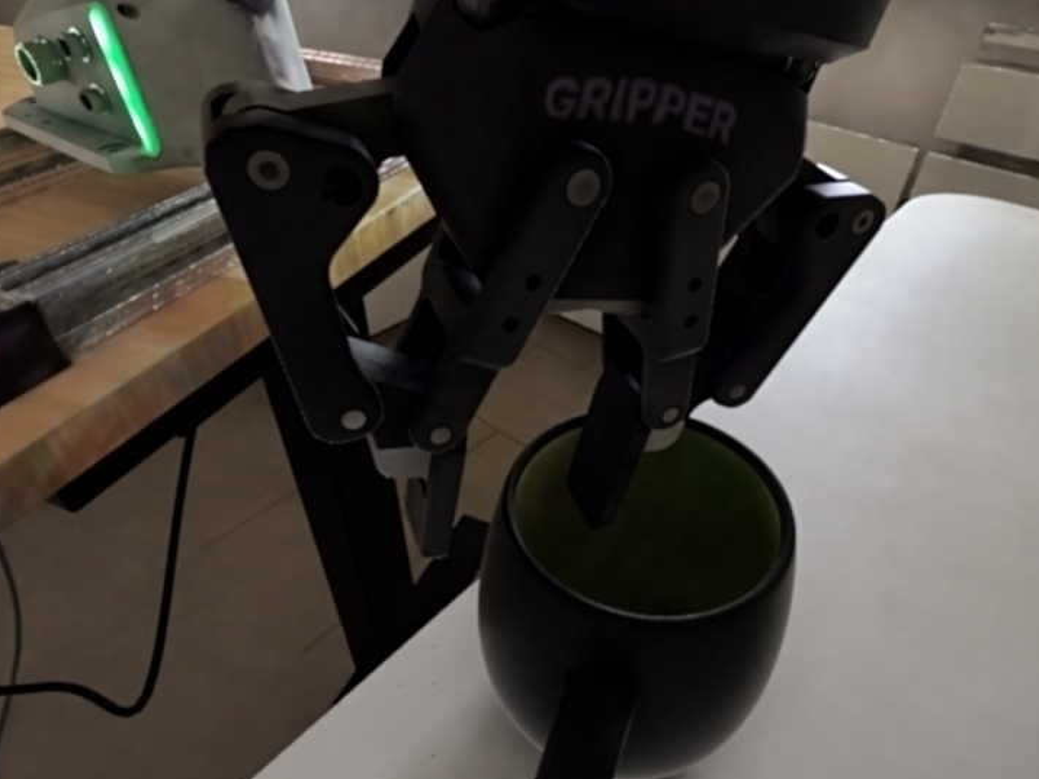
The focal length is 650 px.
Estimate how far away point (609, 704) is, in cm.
16.6
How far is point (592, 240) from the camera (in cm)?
12.3
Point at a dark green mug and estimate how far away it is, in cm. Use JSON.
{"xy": [587, 656], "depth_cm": 17.1}
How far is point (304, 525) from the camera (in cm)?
128.6
